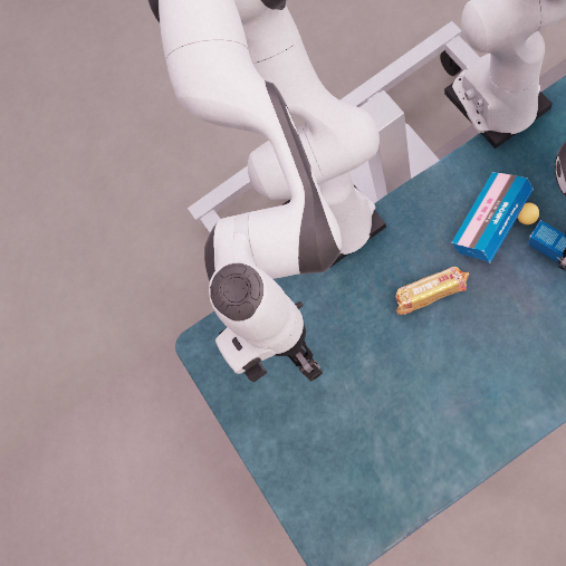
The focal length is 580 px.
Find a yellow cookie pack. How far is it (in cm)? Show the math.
Pixel: (431, 288)
Edges: (397, 302), (469, 274)
Size in the image = √((469 − 397)² + (302 − 274)²) = 77 px
Physical size ≈ 17.5 cm
Depth = focal length × physical size / size in the image = 580 × 17.5 / 77 = 131.8 cm
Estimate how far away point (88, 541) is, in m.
2.08
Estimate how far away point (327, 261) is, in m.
0.79
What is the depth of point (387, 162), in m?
1.63
